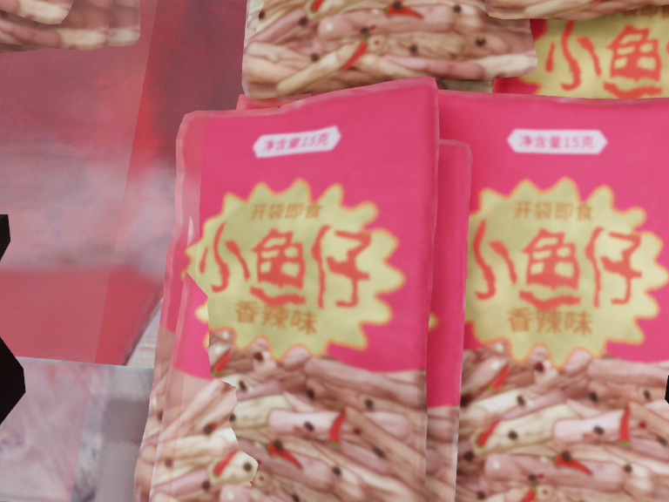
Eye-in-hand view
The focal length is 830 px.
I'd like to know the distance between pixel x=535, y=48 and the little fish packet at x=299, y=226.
86 mm
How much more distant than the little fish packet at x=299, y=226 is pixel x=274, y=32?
37 mm
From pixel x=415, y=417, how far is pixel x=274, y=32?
118 mm
